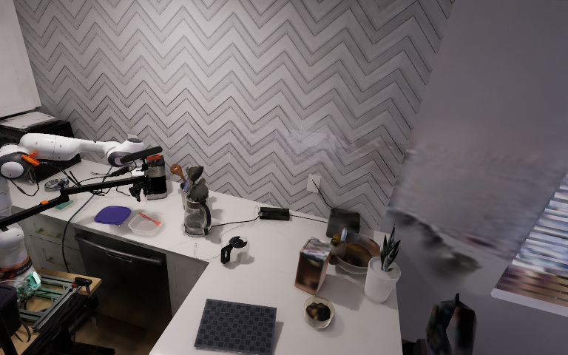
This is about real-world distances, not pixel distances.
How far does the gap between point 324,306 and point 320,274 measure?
13.6 centimetres

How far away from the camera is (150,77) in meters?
1.90

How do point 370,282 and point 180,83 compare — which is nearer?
point 370,282

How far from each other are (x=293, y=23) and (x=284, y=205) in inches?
43.45

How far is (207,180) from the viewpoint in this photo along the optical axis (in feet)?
7.01

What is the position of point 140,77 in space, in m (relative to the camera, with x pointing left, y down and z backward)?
(0.904, -0.633, -1.916)

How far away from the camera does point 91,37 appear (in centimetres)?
188.3

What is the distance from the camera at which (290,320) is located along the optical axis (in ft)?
4.33

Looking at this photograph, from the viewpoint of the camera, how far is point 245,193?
210.1cm

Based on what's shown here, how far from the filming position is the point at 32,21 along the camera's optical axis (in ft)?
6.37

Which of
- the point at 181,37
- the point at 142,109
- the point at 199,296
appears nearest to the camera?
the point at 199,296

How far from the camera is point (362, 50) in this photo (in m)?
1.53

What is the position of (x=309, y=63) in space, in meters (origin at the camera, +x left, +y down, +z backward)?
(-0.136, -0.607, -1.620)

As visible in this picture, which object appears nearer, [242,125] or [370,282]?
[370,282]

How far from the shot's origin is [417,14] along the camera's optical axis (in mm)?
1403

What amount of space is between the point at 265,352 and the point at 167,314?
3.276 ft

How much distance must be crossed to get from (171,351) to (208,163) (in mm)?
1195
